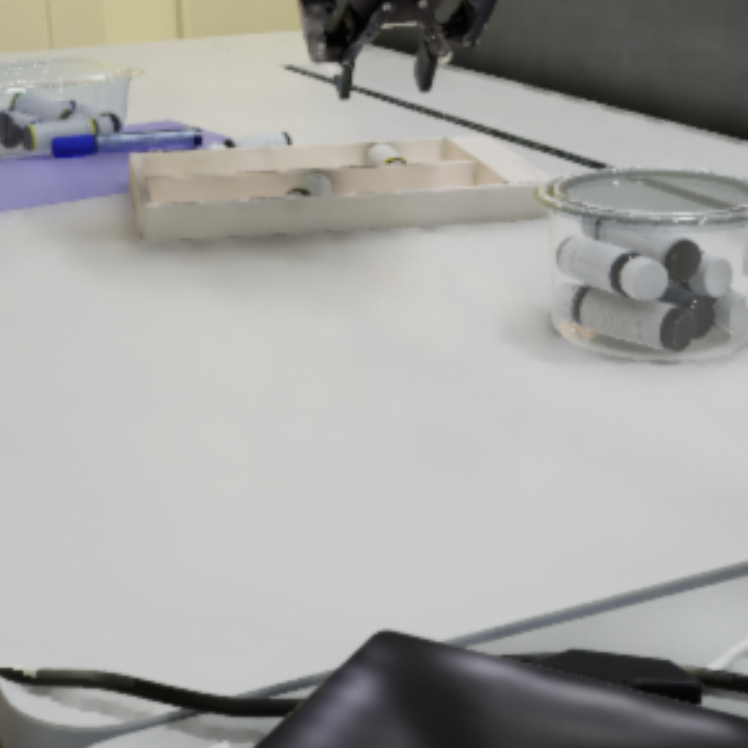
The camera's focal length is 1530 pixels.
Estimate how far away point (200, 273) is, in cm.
95.1
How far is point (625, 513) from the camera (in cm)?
60.2
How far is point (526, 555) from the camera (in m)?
0.57
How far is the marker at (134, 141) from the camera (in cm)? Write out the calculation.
Real size ≈ 9.3 cm
Edge pixels: (93, 144), (201, 137)
Apparent size = √((201 - 93)² + (144 - 137)²) = 108 px
Distance = focal length · real size / apparent size = 1530 · 9.3 / 108 = 131.8 cm
